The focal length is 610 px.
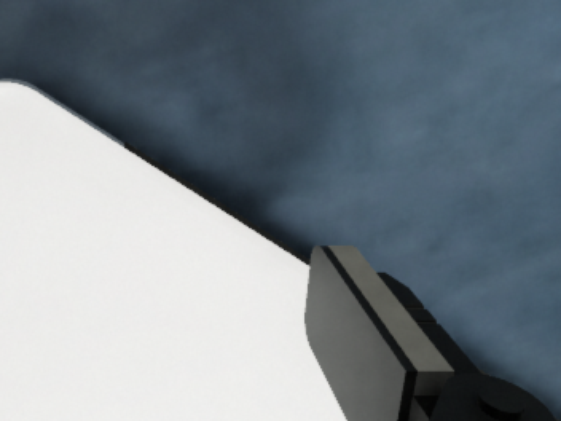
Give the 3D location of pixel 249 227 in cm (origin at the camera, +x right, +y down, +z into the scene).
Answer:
(-0.9, 0.4, 14.4)

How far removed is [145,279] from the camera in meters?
0.137

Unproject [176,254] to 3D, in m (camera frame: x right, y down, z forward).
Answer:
(-0.024, 0.010, 0.136)

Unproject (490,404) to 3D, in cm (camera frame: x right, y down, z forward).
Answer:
(2.2, 2.2, 8.9)

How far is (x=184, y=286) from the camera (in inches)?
5.55

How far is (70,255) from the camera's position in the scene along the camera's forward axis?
12.9cm

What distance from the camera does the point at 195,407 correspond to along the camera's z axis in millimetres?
159

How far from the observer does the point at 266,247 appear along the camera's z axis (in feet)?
0.469

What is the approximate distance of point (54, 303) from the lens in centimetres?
13.4

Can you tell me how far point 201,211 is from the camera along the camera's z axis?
0.134 metres

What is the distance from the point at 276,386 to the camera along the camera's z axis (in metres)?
0.162

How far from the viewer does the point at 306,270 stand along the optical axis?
5.88 inches
